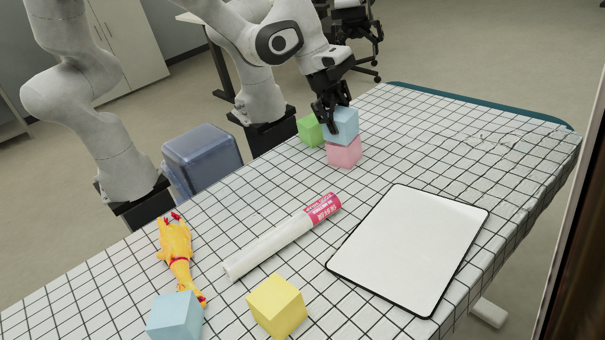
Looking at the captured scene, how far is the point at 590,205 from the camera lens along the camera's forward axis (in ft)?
1.420

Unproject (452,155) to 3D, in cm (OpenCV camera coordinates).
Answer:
(39.1, -3.8, 100.2)

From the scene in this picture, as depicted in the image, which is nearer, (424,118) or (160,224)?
(160,224)

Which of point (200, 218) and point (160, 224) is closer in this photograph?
point (160, 224)

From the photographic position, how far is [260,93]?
126.3 cm

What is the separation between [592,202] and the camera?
0.428 metres

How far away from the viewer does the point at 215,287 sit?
0.799 meters

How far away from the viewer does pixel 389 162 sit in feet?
3.377

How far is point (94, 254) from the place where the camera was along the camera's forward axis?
2.101m

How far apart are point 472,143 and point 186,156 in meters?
0.835

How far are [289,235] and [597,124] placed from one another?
0.581m

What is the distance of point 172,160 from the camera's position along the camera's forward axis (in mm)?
1245

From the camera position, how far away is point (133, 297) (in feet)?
2.688

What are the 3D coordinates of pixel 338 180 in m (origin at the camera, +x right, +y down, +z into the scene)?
(0.093, 0.027, 1.009)

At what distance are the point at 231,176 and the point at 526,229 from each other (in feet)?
2.470

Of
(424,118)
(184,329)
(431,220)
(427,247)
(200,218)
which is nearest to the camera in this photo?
(184,329)

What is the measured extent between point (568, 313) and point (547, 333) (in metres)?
0.088
